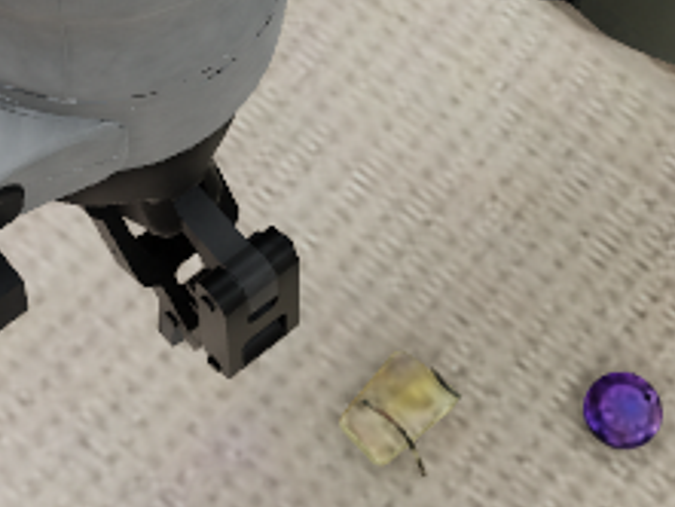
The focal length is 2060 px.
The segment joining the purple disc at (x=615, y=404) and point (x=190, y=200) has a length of 24.0 centimeters.
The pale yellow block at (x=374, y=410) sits 69.6 centimeters from the camera.
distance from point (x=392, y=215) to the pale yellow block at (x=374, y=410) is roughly 7.7 centimeters
